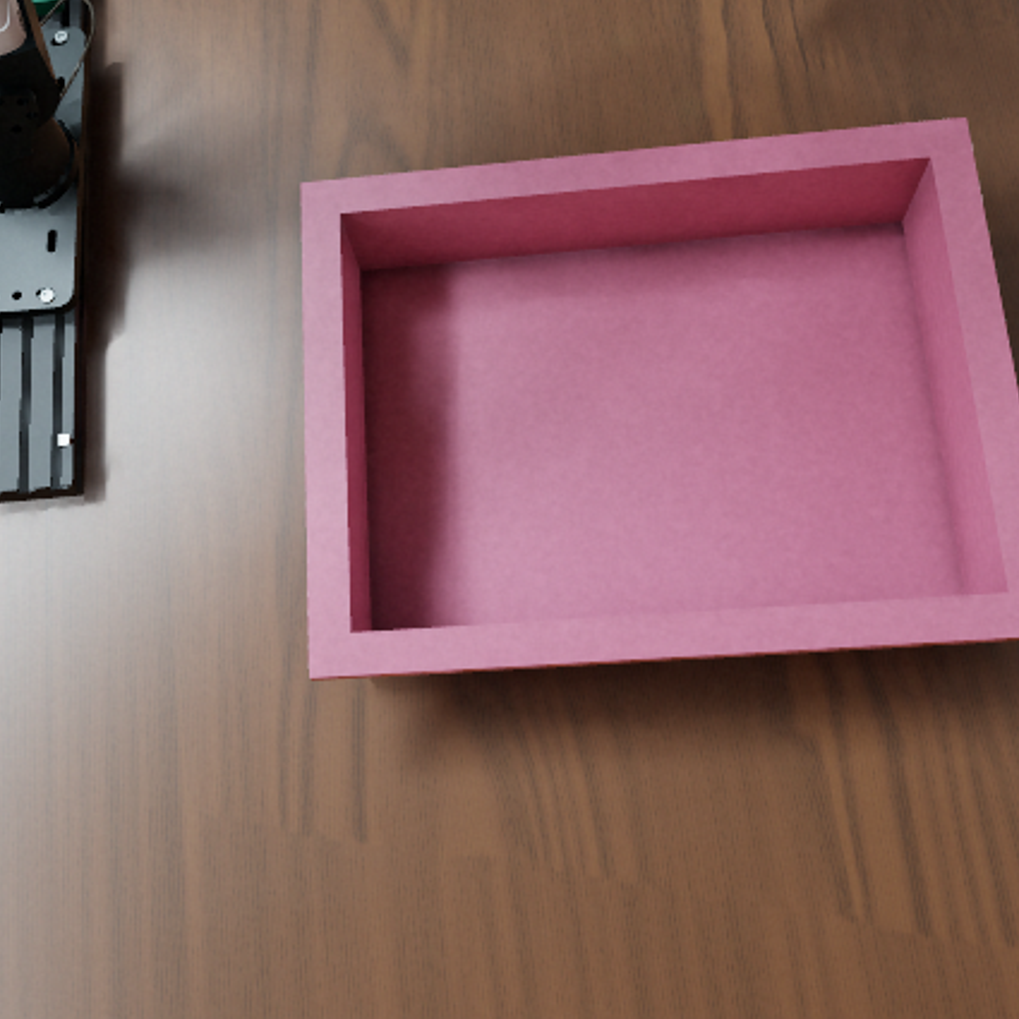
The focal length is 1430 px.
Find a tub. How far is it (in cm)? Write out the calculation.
Location: (727, 466)
Edge pixels: (304, 418), (1016, 377)
Size in pixels = √((1016 − 304)² + (418 − 377)²) = 713 px
True size ≈ 36.6 cm
Depth = focal length × true size ÷ size in pixels = 1430 × 36.6 ÷ 713 = 73.4 cm
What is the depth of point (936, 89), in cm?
86.8
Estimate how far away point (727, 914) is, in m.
0.74
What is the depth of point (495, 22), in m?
0.93
